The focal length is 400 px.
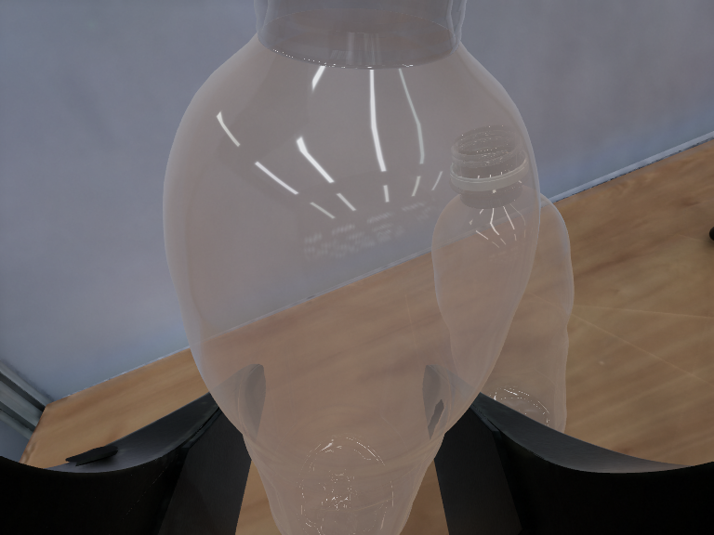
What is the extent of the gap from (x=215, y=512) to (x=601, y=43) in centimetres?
52.1

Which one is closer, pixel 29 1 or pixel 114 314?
pixel 29 1

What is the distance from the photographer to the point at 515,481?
0.075 metres

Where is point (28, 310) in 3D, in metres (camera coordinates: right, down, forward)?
(-0.340, 0.045, 0.409)

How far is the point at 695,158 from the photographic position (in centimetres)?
44.9

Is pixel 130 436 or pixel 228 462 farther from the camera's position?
pixel 228 462

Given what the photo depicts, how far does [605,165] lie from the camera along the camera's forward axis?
1.631ft

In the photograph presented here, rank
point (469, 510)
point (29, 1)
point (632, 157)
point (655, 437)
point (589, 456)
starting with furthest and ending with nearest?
point (632, 157) → point (29, 1) → point (655, 437) → point (469, 510) → point (589, 456)

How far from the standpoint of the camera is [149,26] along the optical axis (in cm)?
31.3

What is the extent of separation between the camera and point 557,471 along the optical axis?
0.062 meters

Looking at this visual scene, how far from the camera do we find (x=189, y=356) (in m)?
0.433

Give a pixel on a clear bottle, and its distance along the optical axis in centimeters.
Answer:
[391, 160], 4.0 centimeters

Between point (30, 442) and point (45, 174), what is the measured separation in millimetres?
269

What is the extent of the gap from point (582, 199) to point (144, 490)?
0.498 m

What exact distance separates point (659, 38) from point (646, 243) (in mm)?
239

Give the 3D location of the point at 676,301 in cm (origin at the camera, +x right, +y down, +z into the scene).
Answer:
(25.3, 2.7, 31.3)

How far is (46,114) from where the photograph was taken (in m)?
0.327

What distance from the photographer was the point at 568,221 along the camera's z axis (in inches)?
16.80
